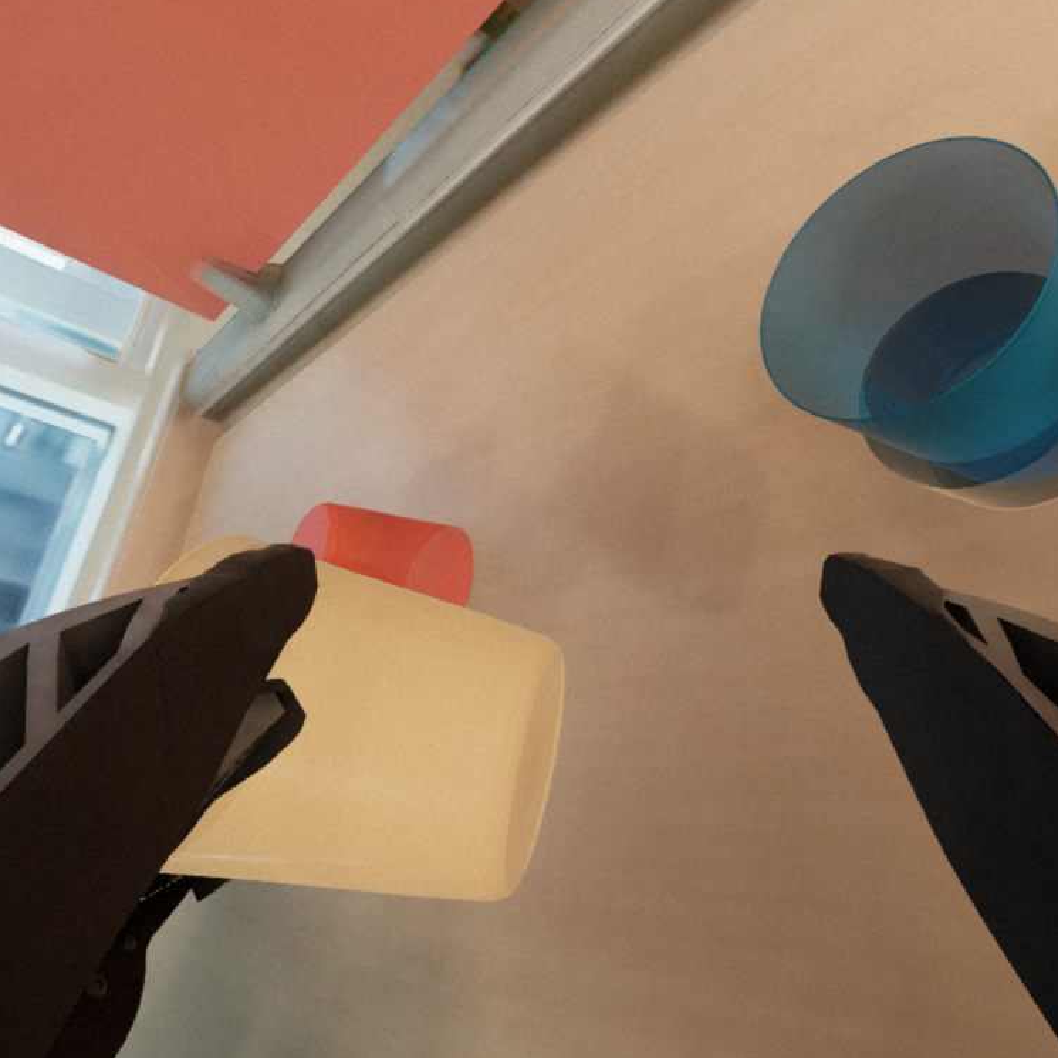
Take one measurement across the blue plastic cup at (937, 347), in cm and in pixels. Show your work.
Physical size: about 10.2 cm
Endpoints: (867, 169), (1002, 509)
Apparent size = sqrt((1002 - 867)^2 + (509 - 169)^2) = 366 px
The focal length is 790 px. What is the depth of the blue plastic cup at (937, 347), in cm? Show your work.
Depth = focal length * physical size / apparent size = 790 * 10.2 / 366 = 22.0 cm
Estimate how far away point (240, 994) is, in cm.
48.0
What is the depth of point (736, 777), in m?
0.28
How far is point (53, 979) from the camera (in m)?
0.07
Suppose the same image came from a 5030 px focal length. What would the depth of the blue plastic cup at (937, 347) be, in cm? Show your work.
Depth = focal length * physical size / apparent size = 5030 * 10.2 / 366 = 140.2 cm
